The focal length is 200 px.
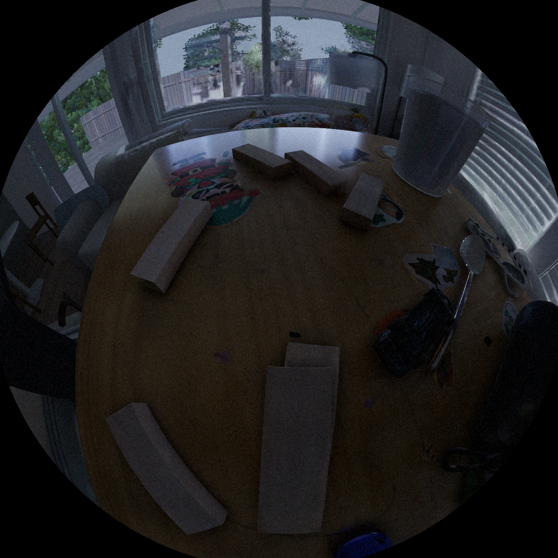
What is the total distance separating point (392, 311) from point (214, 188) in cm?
18.3

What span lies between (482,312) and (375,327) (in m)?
0.122

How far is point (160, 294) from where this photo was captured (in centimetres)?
11.4

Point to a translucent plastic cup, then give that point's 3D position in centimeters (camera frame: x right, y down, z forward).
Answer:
(432, 161), at (17.5, -13.4, 15.2)

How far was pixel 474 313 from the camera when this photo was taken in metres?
0.109

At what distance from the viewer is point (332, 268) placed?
127 mm

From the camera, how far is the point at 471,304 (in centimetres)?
11.3

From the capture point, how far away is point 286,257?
0.131 m

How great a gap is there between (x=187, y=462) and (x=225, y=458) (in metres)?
0.022

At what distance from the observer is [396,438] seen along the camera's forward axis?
0.233ft

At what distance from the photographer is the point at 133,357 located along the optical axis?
0.300 feet

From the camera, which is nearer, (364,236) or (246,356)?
(246,356)

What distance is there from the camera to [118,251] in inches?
5.23

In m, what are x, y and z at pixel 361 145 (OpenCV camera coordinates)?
(0.136, -0.220, 0.259)

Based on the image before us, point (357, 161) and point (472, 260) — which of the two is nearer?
point (472, 260)

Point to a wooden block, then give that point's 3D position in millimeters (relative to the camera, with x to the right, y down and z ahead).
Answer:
[137, 448], at (-68, 82, 54)

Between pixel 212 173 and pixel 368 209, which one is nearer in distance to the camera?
pixel 368 209

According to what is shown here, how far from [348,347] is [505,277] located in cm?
21.9

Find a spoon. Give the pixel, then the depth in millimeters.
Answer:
(470, 258), 136 millimeters

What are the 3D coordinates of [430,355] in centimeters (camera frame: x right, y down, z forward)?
(9.6, 4.8, 9.5)
